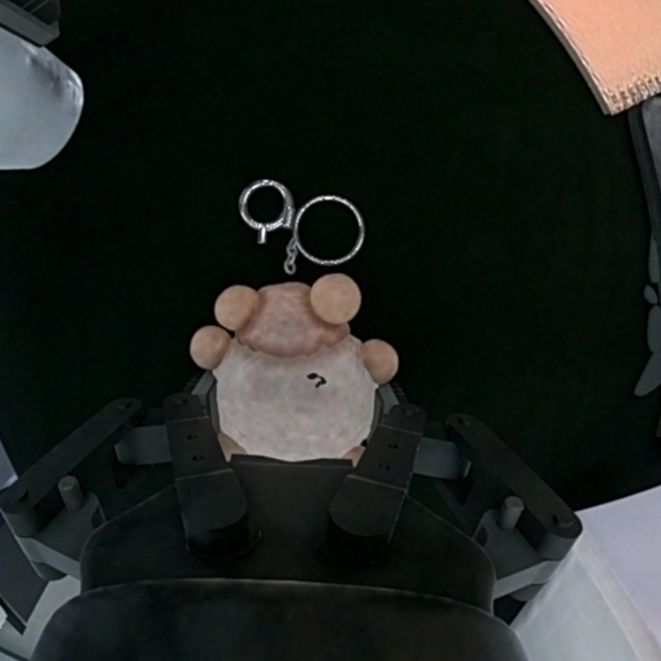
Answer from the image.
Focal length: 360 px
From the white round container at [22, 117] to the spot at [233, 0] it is 10.2 cm.
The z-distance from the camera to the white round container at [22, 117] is 8.3 cm.
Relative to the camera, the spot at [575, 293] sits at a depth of 15.7 cm.
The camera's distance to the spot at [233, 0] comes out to 11.1 cm.
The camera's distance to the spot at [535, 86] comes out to 12.8 cm.
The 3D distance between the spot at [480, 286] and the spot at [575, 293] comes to 5.9 cm.
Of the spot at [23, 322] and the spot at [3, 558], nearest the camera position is the spot at [23, 322].
